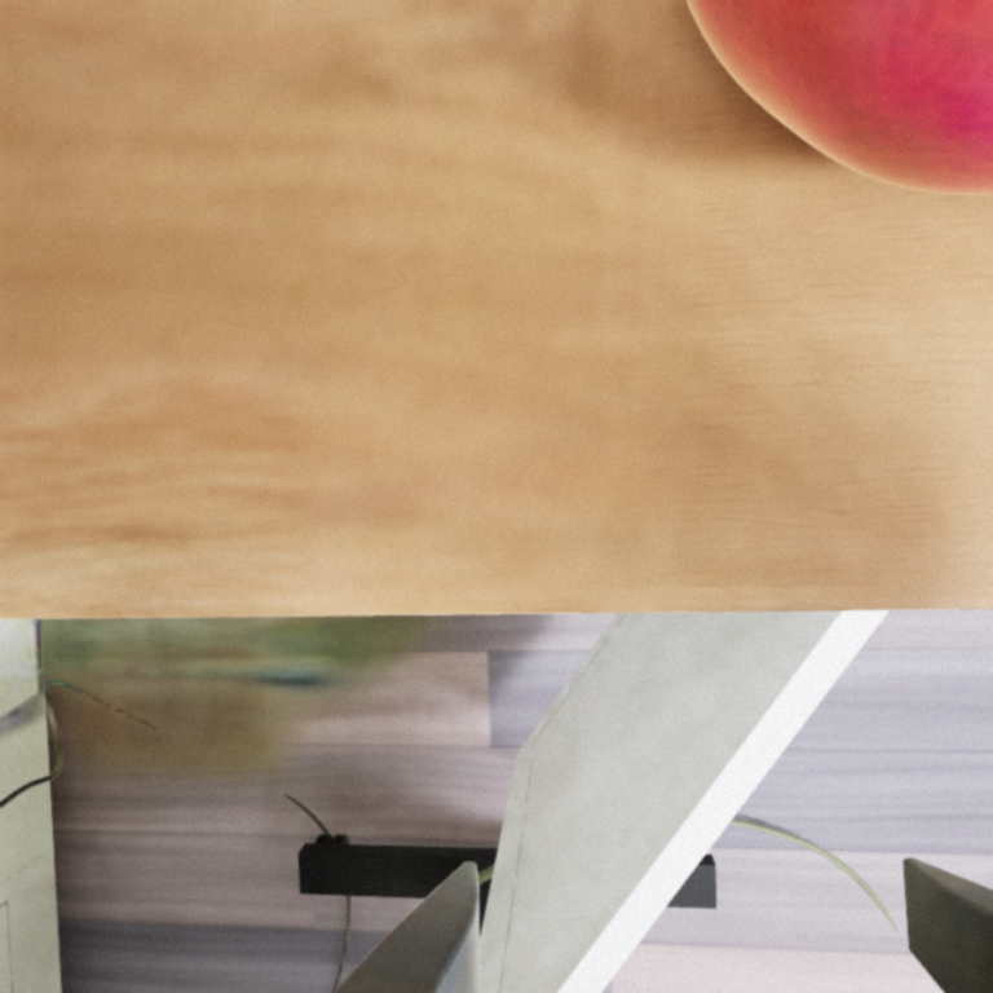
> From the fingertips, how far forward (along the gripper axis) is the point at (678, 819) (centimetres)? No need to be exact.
26 cm
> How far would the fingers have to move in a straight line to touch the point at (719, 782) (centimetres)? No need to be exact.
26 cm
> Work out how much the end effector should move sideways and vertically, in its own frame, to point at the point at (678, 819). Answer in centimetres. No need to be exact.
6 cm right, 7 cm down
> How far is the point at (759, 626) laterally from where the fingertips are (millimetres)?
124 mm right
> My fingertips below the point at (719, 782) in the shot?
yes
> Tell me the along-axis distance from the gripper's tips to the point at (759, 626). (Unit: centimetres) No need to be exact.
32 cm
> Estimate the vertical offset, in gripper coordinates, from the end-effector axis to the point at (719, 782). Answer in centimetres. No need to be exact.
5 cm down
